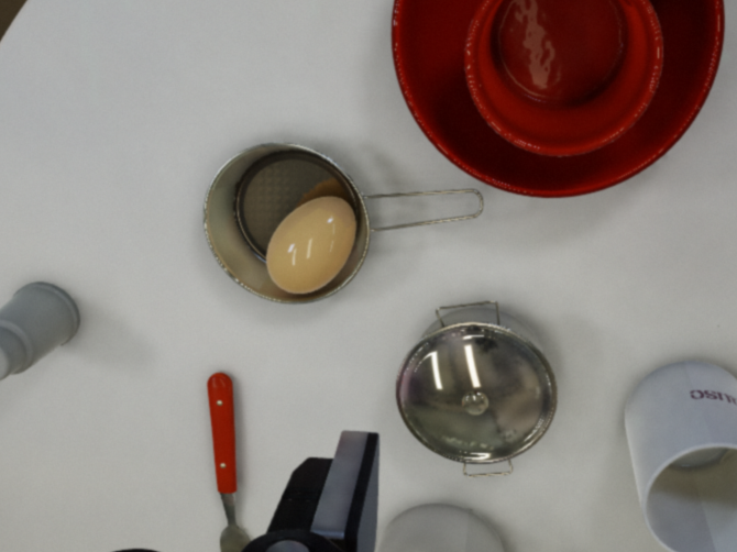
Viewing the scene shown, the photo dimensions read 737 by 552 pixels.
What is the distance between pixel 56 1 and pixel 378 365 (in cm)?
29.1

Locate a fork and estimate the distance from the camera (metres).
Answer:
(239, 537), 0.636 metres

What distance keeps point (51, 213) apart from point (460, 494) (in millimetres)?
328

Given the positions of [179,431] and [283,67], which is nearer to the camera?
[283,67]

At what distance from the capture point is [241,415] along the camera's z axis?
60.0 cm

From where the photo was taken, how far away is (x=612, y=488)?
1.877 ft

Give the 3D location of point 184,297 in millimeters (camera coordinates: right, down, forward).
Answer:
(-119, 14, 573)

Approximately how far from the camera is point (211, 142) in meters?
0.530

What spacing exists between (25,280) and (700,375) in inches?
17.24

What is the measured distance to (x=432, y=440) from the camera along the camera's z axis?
534mm

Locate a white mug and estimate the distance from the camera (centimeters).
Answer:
(696,406), 47.5 centimeters

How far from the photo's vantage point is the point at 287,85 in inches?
20.04

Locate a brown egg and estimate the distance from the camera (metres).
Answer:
(318, 232), 0.493 metres

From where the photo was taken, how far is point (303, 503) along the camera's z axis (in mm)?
130

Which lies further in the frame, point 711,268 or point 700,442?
point 711,268

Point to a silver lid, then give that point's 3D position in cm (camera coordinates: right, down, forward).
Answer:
[463,377], at (5.6, 6.0, 50.6)

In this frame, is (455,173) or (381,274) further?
(381,274)

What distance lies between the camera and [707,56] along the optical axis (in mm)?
411

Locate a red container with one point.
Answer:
[527, 73]

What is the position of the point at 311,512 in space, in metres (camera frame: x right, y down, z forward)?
(-0.008, 0.035, 0.127)

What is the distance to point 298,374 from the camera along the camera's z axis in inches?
22.85

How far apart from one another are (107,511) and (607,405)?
37.3cm
